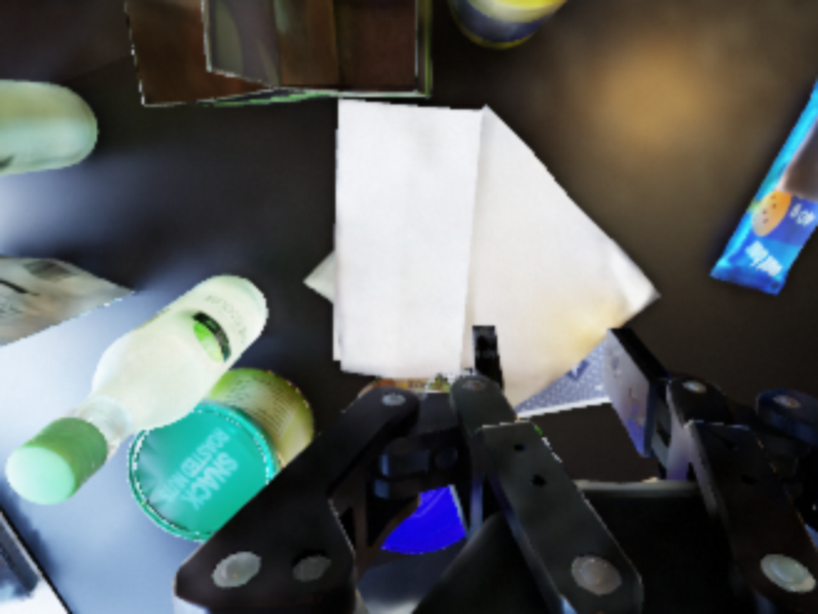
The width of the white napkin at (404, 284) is 8 cm.
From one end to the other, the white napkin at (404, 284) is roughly 17 cm.
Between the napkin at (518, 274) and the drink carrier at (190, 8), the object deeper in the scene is the napkin.
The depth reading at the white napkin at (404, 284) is 33 cm.
